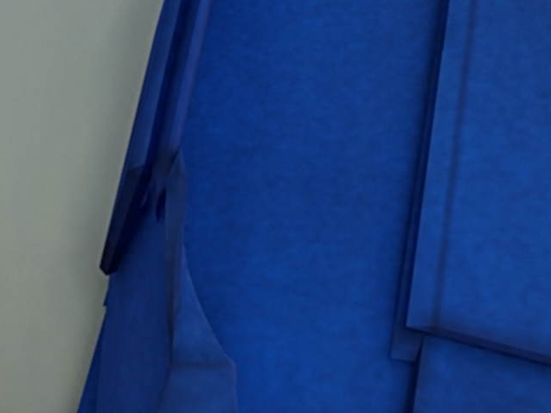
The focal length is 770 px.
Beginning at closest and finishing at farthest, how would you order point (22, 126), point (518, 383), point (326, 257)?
point (518, 383), point (326, 257), point (22, 126)

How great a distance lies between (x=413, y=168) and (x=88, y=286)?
0.09 meters

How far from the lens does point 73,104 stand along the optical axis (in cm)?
23.2

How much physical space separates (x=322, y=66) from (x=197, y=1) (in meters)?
0.08

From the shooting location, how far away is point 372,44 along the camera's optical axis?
21.4 centimetres

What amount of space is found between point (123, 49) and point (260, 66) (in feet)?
0.16

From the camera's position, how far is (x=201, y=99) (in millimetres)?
217

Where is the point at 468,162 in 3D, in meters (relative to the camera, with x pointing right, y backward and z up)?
(0.046, -0.185, 0.010)

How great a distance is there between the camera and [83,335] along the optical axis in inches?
7.94

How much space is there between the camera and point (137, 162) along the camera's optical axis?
0.433 ft

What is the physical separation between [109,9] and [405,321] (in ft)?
0.46

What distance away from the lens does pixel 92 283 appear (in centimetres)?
20.7

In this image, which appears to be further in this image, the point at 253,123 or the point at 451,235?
the point at 253,123

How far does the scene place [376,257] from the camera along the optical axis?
0.618 feet

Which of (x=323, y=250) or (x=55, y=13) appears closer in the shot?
(x=323, y=250)

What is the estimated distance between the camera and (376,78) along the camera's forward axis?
20.9 centimetres

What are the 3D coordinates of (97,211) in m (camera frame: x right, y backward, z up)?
(-0.050, -0.216, -0.001)

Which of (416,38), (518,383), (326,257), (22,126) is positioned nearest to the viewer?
(518,383)

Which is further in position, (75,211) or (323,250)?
(75,211)

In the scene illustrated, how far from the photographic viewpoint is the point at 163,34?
14.4 cm

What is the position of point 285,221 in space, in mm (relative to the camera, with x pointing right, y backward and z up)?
(3, -197, -4)
